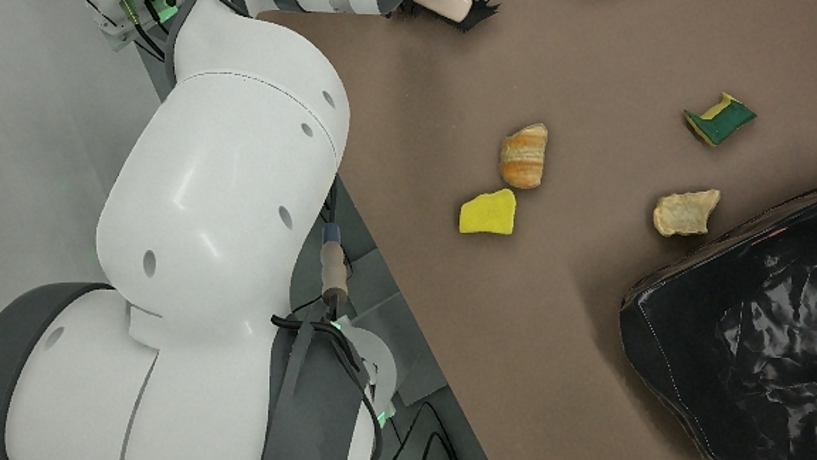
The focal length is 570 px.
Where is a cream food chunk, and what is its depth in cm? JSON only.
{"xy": [691, 210], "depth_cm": 72.8}
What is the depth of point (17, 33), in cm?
130.8
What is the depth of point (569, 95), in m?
0.796
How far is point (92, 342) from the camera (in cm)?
28.6
